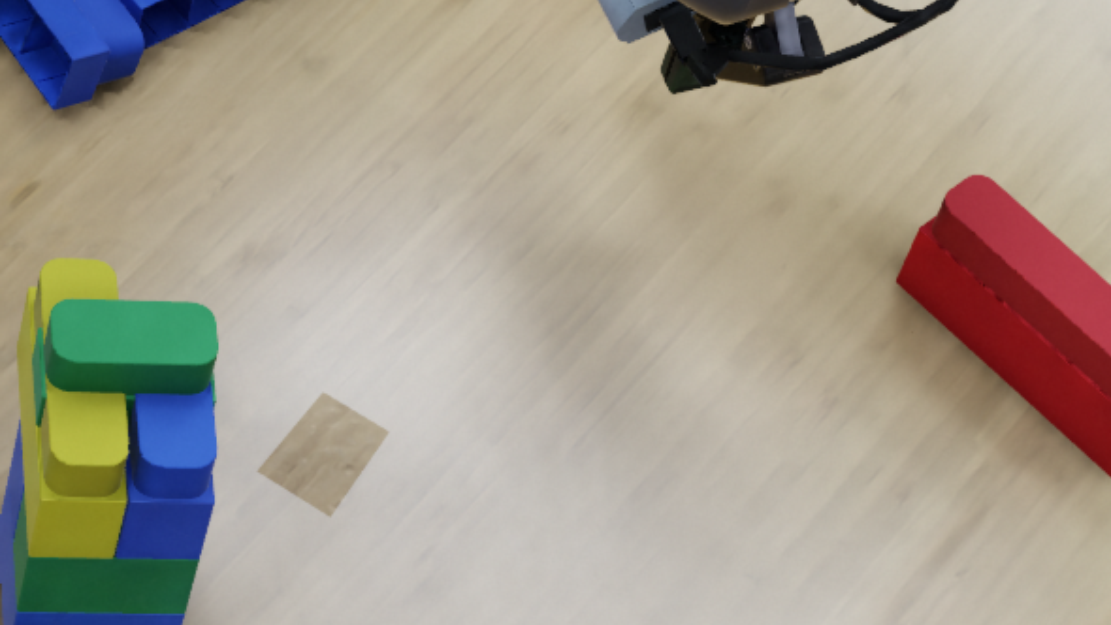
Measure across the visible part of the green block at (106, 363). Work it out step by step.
Real size ≈ 6.8 cm
Opposite edges: (32, 363), (214, 363)
Size in the image = 214 - 32 = 182 px
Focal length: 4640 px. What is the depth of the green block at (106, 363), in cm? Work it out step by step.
Depth = focal length × real size / size in the image = 4640 × 6.8 / 182 = 173.4 cm
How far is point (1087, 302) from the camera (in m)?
1.90
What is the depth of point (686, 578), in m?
1.84
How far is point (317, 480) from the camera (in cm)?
182.9
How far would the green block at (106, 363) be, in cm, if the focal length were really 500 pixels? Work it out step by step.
Depth = focal length × real size / size in the image = 500 × 6.8 / 182 = 18.7 cm
